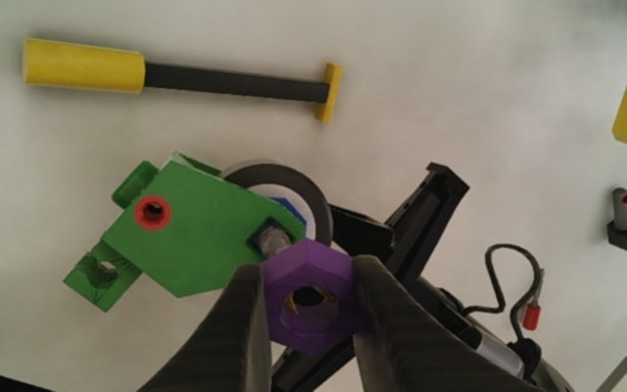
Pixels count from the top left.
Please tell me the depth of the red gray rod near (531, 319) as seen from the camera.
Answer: 0.530 metres
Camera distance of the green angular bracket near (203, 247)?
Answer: 0.197 metres
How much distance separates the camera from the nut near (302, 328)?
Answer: 0.119 metres
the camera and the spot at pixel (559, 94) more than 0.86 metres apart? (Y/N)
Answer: N
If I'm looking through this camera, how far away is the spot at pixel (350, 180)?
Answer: 0.340 metres
